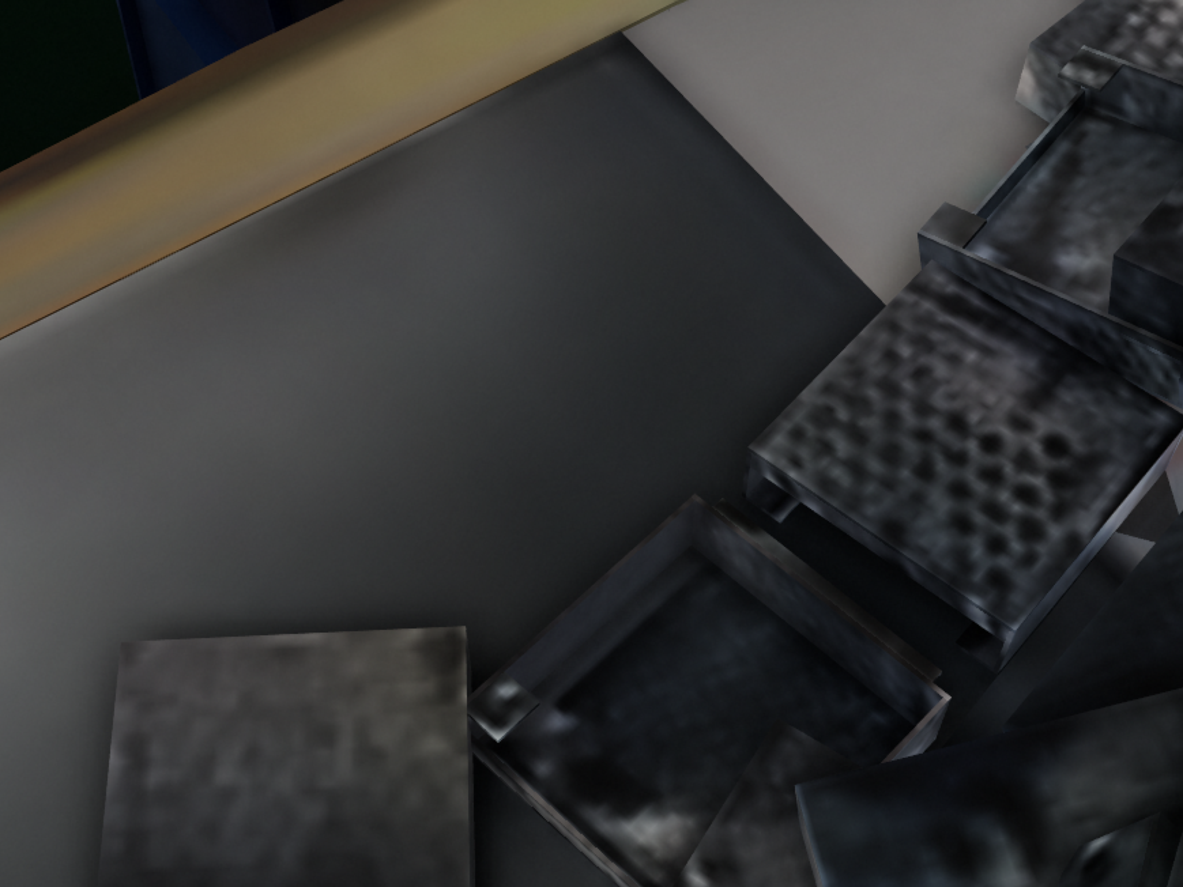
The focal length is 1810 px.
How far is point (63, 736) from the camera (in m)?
0.227
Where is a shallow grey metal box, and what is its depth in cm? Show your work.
Location: (982, 455)
Edges: (830, 362), (1099, 550)
Span in the image = √((1099 - 830)² + (550 - 362)²) = 328 px
Physical span ≈ 4.3 cm
Distance = focal length × physical span / span in the image = 1810 × 4.3 / 328 = 23.7 cm
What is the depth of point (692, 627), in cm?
23.6
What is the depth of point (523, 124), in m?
0.283
